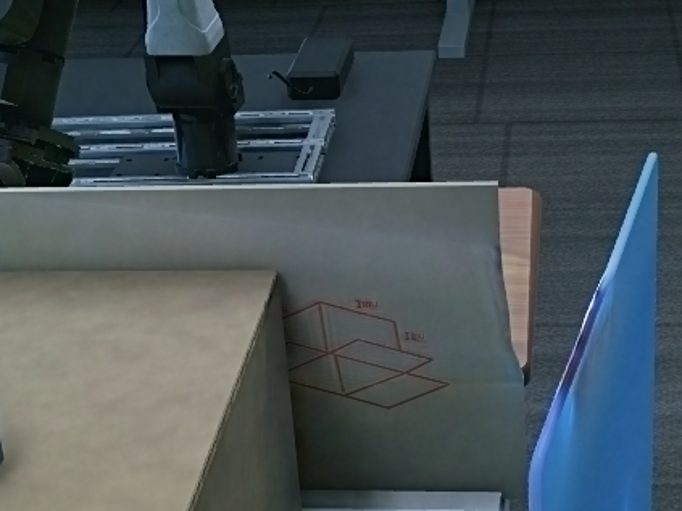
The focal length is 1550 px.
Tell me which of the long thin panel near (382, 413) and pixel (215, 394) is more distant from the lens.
the long thin panel near (382, 413)
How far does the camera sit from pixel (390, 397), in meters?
approx. 1.108 m
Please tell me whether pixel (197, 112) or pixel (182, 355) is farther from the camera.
pixel (197, 112)
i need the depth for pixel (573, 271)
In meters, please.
approx. 2.917 m
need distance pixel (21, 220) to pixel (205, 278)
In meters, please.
approx. 0.132 m
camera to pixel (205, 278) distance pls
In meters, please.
approx. 1.052 m
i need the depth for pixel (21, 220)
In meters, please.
approx. 1.059 m
